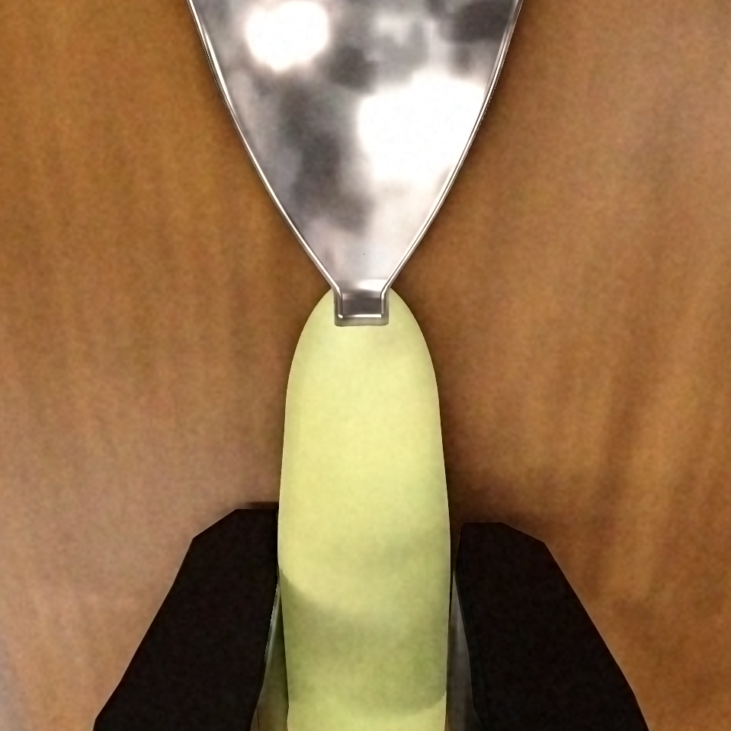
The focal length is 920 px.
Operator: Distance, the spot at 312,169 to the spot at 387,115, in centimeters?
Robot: 0.9
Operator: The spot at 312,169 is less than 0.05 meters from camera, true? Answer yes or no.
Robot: No.
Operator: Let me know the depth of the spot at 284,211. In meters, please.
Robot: 0.092
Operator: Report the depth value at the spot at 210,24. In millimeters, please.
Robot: 84
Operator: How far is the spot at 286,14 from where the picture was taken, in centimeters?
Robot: 8.6
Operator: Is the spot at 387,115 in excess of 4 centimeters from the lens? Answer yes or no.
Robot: Yes.
